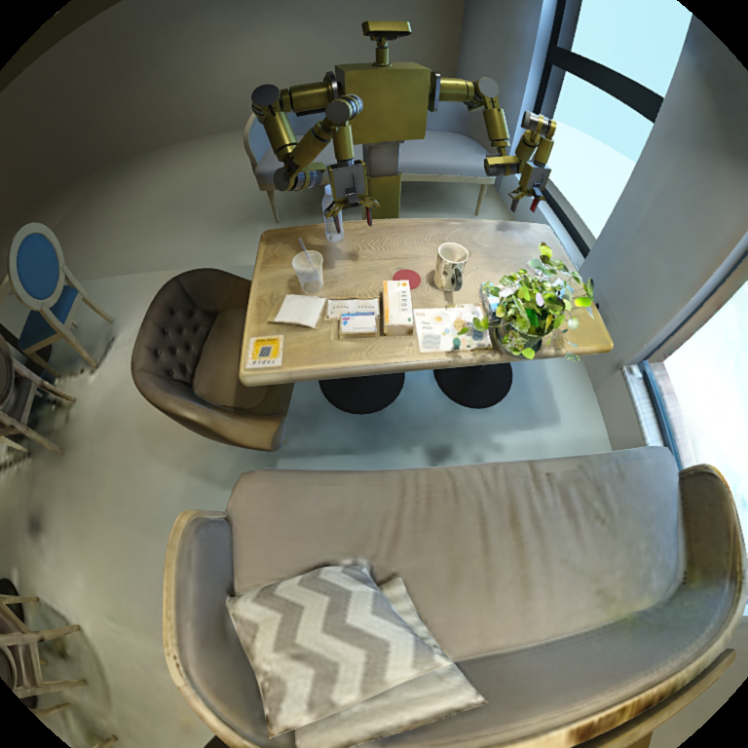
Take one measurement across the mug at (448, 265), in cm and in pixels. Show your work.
Real span ≈ 8.3 cm
Edges: (436, 263), (464, 269)
Span in the image = √((464 − 436)² + (269 − 263)²) = 29 px
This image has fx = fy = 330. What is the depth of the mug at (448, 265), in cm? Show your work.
Depth = focal length × real span / span in the image = 330 × 8.3 / 29 = 94.4 cm
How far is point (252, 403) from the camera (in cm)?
108.4
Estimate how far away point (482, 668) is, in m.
0.609
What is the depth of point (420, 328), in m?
0.923
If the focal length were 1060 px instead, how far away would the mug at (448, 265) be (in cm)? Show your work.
Depth = focal length × real span / span in the image = 1060 × 8.3 / 29 = 303.4 cm
